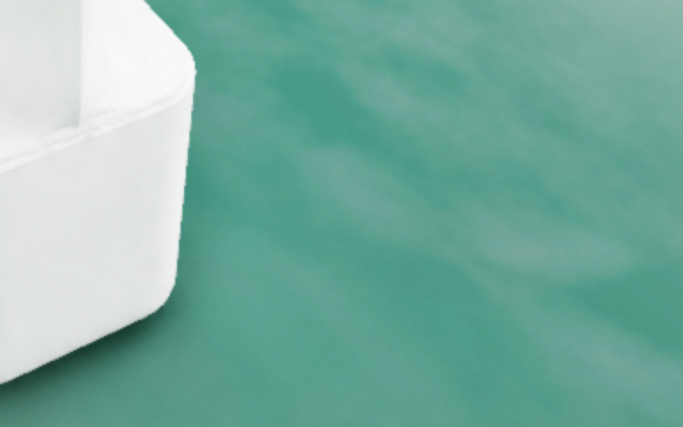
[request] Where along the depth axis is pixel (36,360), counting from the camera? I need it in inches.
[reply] around 6 inches
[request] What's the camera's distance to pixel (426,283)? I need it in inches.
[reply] around 7 inches
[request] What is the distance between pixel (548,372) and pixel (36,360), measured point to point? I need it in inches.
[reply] around 3 inches
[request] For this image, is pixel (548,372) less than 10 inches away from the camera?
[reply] yes
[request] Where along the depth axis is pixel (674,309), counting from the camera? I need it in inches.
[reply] around 7 inches
